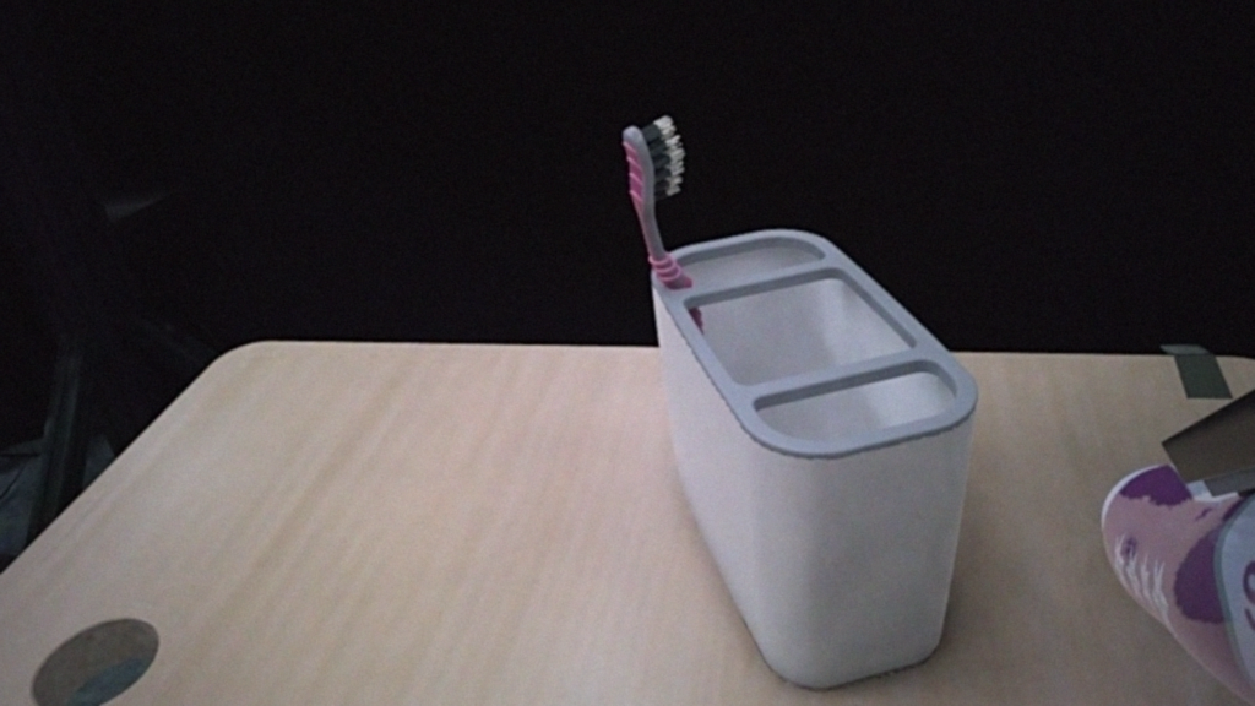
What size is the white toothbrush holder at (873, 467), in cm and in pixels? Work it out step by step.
True size ≈ 18.2 cm
Edge pixels: (798, 231), (865, 681)
Size in pixels = √((865 − 798)² + (681 − 231)²) = 455 px
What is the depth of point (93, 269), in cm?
125.1
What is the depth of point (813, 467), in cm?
29.4
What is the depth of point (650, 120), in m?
1.484
